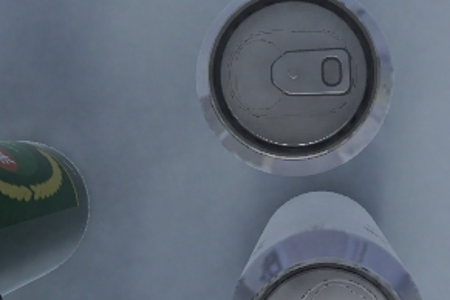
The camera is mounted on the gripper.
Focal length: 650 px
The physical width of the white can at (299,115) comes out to 6.4 centimetres.
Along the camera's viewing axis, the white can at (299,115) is 20.4 centimetres out.
